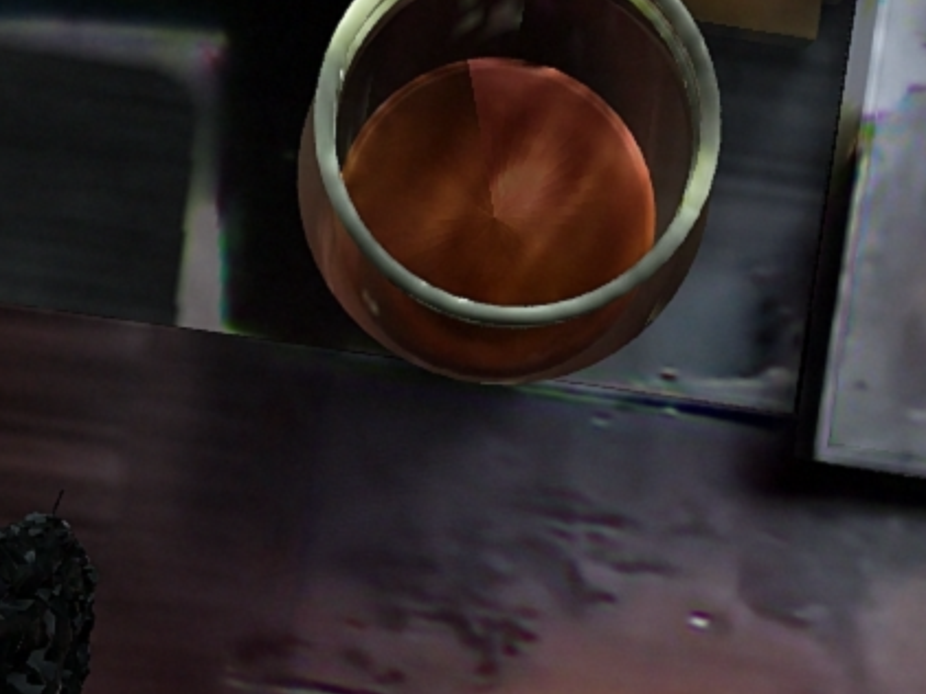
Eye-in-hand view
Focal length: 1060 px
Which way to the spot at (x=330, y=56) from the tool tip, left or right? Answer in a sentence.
It's left for the spot at (x=330, y=56).
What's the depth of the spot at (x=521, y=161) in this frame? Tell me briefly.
Roughly 24.1 cm from the viewpoint.
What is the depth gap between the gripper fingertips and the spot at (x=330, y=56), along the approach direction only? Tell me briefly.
6.3 cm from the fingertips.
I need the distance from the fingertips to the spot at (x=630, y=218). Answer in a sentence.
Distance is 14.3 cm.
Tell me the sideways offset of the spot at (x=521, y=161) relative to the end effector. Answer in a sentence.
It's 0.7 cm right.
